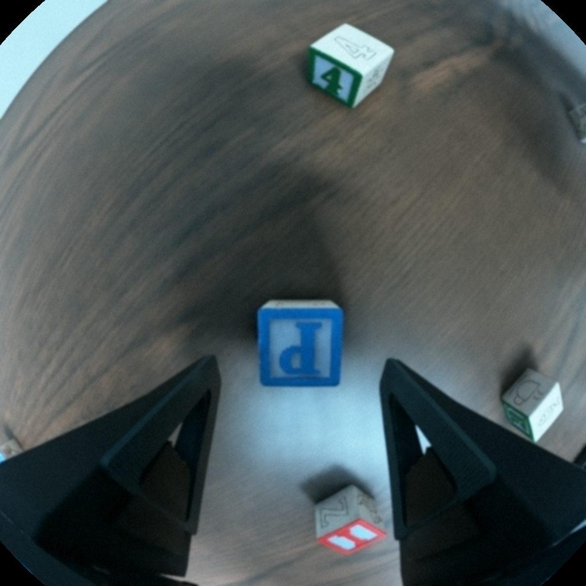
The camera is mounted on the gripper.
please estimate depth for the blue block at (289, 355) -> Seen from the camera, the blue block at (289, 355) lies at a depth of 3.7 in.
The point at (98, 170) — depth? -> Relative to the camera, the point at (98, 170) sits at a depth of 4.7 in.
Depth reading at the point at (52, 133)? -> The camera sees the point at (52, 133) at a depth of 4.7 in.
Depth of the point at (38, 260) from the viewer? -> In camera coordinates, the point at (38, 260) has a depth of 5.0 in.
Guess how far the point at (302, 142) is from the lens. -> Looking through the camera, the point at (302, 142) is about 4.6 in away.
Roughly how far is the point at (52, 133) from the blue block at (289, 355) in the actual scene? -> Measured point to point, the point at (52, 133) and the blue block at (289, 355) are 9.5 in apart.
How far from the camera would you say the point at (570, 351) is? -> From the viewpoint of this photo, the point at (570, 351) is 4.8 in away.
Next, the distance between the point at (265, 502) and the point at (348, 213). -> As the crow flies, the point at (265, 502) to the point at (348, 213) is 7.1 in.
